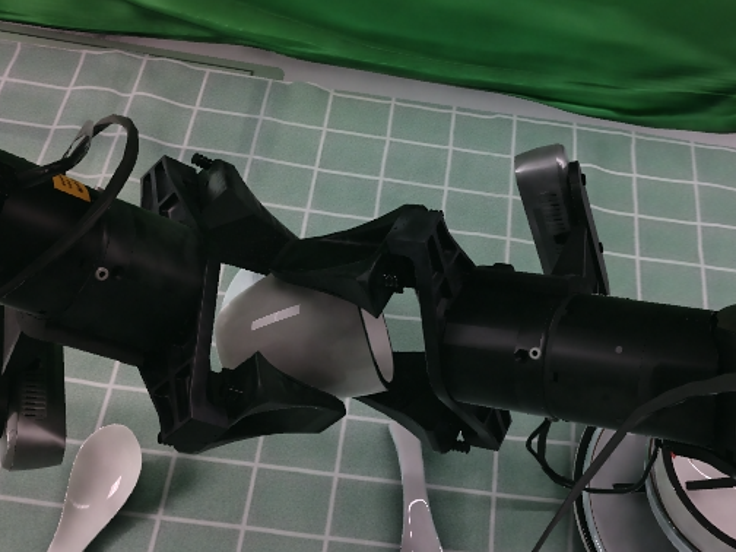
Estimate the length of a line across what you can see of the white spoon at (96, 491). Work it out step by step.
Actual size: about 3.4 cm
Edge pixels: (68, 483), (126, 500)
Apparent size = sqrt((126 - 68)^2 + (500 - 483)^2) = 60 px
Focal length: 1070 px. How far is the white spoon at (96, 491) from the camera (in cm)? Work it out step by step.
Distance from the camera = focal length * actual size / apparent size = 1070 * 3.4 / 60 = 60.6 cm
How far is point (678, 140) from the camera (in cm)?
83.6
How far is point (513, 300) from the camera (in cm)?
46.8
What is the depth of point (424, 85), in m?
0.834
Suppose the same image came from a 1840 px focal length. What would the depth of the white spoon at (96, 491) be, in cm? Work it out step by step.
Distance from the camera = focal length * actual size / apparent size = 1840 * 3.4 / 60 = 104.3 cm
